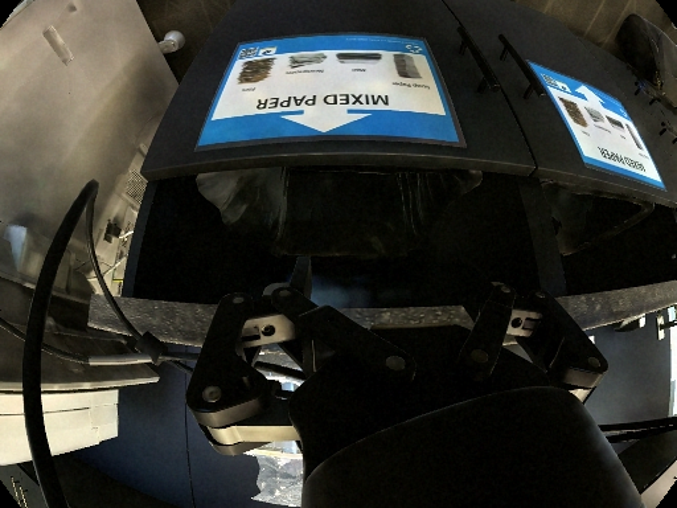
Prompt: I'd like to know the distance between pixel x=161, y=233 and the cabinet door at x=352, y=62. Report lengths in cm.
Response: Looks like 31.8 centimeters.

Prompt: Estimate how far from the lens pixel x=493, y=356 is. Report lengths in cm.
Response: Pixel x=493, y=356 sits about 7.0 centimeters away.

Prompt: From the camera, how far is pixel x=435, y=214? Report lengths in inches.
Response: I'd estimate 18.3 inches.

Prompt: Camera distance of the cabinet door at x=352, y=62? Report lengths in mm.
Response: Looks like 299 millimeters.

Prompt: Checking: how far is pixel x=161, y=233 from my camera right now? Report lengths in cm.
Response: 29.3 centimeters or so.

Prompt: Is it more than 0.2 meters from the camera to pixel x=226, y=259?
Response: Yes

